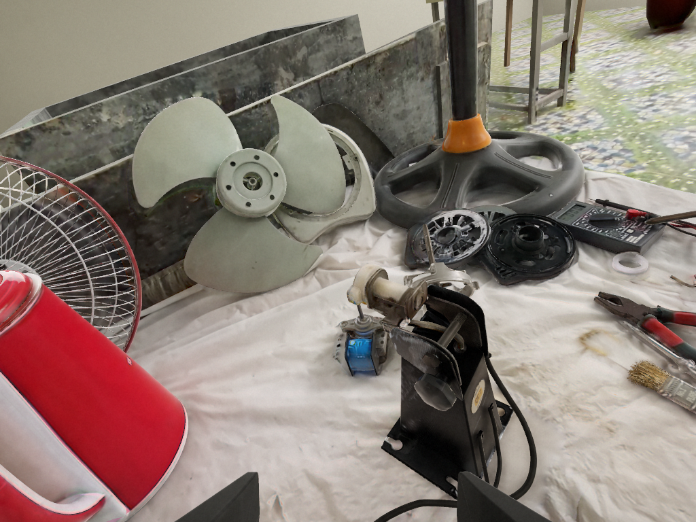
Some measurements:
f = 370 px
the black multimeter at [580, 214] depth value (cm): 57.3
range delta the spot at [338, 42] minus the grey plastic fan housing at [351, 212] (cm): 59.6
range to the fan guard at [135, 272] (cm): 54.3
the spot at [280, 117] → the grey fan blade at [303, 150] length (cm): 6.8
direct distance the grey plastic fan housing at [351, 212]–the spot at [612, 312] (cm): 44.1
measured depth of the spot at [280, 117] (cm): 65.9
